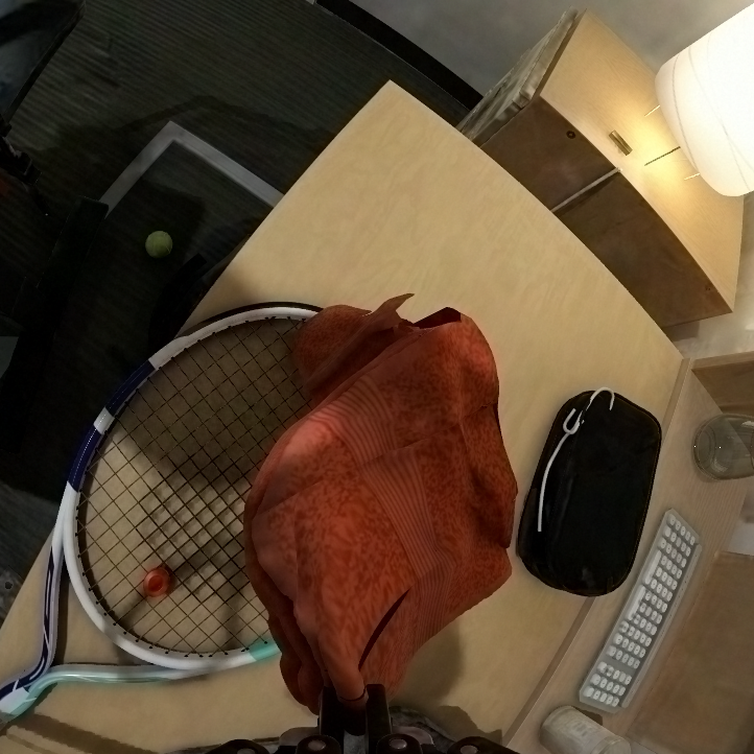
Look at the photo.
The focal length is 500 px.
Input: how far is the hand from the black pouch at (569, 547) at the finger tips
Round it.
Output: 38 cm
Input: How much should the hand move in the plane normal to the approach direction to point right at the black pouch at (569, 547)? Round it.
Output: 23 cm to the right and 2 cm down
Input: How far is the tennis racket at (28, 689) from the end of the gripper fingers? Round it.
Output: 36 cm
